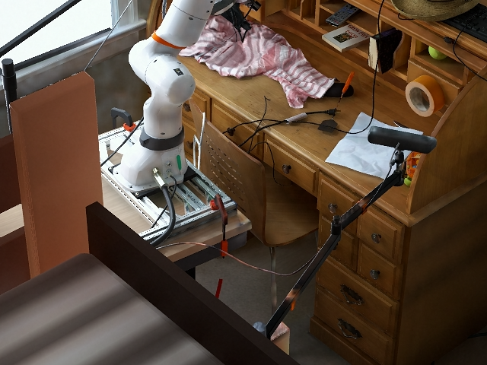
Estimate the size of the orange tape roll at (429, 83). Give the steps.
Physical size ≈ 11.7 cm
Opposite edges: (415, 79), (435, 112)
Apparent size = √((435 - 415)² + (112 - 79)²) = 39 px
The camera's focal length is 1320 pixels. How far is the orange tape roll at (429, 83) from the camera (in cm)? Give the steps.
Depth = focal length · physical size / apparent size = 1320 · 11.7 / 39 = 396.0 cm
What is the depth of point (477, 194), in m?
4.006
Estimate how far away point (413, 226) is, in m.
3.833
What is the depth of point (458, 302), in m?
4.259
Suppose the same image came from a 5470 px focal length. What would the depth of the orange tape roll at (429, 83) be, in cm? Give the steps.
Depth = focal length · physical size / apparent size = 5470 · 11.7 / 39 = 1641.0 cm
